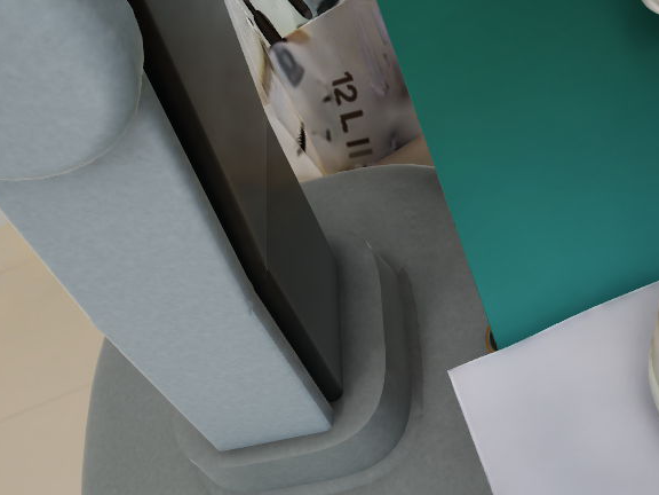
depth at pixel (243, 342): 70.7 cm
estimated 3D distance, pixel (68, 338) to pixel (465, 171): 117.3 cm
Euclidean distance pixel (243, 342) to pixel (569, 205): 35.6 cm
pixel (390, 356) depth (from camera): 88.5 cm
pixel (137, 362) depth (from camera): 72.9 cm
